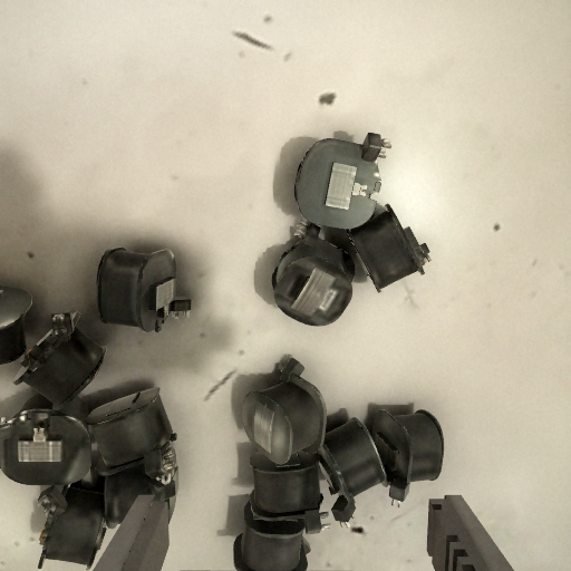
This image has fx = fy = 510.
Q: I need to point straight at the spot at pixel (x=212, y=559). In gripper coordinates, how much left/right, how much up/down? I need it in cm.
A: You'd move 3.9cm to the left and 10.5cm down.
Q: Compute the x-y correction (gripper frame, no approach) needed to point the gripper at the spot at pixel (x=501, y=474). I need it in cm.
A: It's 10.8cm to the right and 6.9cm down.
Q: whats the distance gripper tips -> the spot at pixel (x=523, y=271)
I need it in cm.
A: Something like 17.8cm.
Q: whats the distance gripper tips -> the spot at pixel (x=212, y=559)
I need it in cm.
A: Something like 16.9cm.
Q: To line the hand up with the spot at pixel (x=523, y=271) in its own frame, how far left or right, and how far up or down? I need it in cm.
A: You'd move 10.9cm to the right and 3.7cm up.
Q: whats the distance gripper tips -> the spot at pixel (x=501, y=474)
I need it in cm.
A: Something like 19.1cm.
